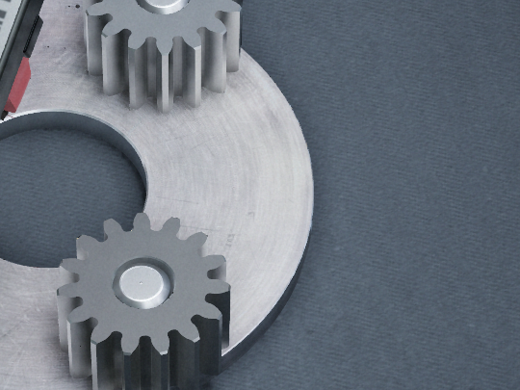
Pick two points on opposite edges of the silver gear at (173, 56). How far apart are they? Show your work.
Physical span ≈ 4.1 cm
Endpoints: (87, 56), (240, 56)
Apparent span = 240 - 87 = 153 px
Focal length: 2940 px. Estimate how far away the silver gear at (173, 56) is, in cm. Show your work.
Depth = focal length * physical span / apparent span = 2940 * 4.1 / 153 = 78.8 cm
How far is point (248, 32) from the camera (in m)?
0.804
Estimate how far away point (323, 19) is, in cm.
80.7
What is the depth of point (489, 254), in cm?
76.0
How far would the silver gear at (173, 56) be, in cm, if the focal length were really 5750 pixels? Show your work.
Depth = focal length * physical span / apparent span = 5750 * 4.1 / 153 = 154.1 cm
